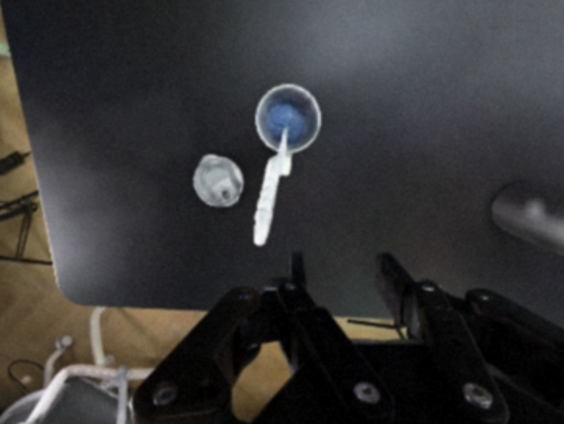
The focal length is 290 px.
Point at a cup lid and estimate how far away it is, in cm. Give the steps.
Position in the image: (214, 189)
Edges: (194, 176), (242, 186)
Apparent size = sqrt((242 - 194)**2 + (186 - 176)**2) = 49 px
Real size ~ 8.7 cm
Distance from the camera = focal length * real size / apparent size = 290 * 8.7 / 49 = 51.5 cm
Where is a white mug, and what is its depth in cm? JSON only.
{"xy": [312, 100], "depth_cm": 37.6}
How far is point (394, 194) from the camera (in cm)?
54.2
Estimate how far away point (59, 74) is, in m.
0.478
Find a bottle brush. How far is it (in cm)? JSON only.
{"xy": [293, 117], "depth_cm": 41.2}
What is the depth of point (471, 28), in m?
0.461
